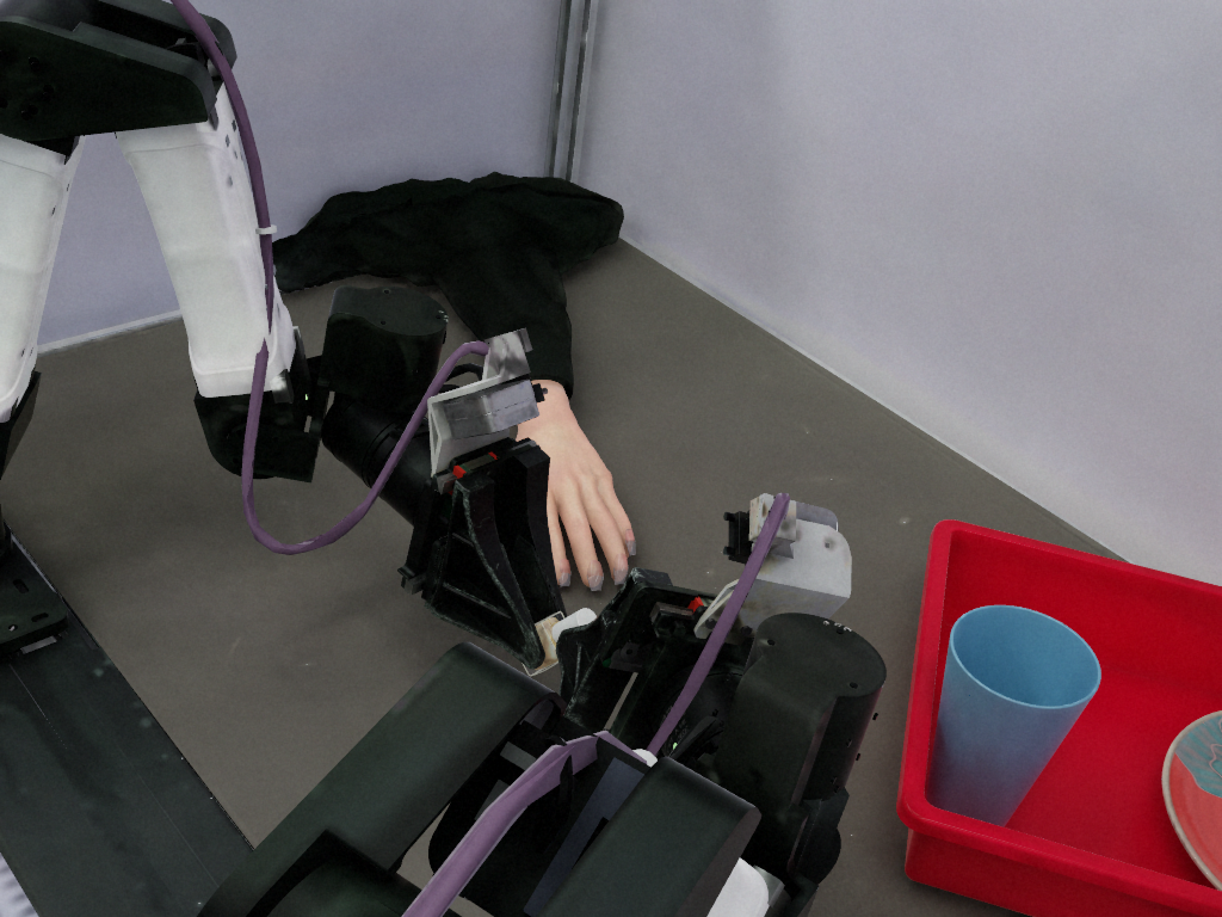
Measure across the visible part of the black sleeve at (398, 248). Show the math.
Actual size ~ 28.8 cm
Edge pixels: (282, 238), (577, 264)
Size in the image = sqrt((577 - 282)**2 + (264 - 238)**2) = 296 px
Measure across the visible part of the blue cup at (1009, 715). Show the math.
Actual size ~ 7.5 cm
Edge pixels: (940, 696), (1067, 732)
Size in the image = sqrt((1067 - 940)**2 + (732 - 696)**2) = 132 px
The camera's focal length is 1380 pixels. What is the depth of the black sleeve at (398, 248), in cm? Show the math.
Depth = focal length * actual size / size in the image = 1380 * 28.8 / 296 = 134.3 cm
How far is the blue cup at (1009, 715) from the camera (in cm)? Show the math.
Depth = focal length * actual size / size in the image = 1380 * 7.5 / 132 = 78.4 cm
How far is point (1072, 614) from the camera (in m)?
1.01
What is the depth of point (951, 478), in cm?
120.2
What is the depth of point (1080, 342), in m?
1.16
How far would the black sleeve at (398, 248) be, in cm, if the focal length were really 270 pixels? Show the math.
Depth = focal length * actual size / size in the image = 270 * 28.8 / 296 = 26.3 cm
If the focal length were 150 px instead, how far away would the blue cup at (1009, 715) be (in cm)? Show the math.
Depth = focal length * actual size / size in the image = 150 * 7.5 / 132 = 8.5 cm
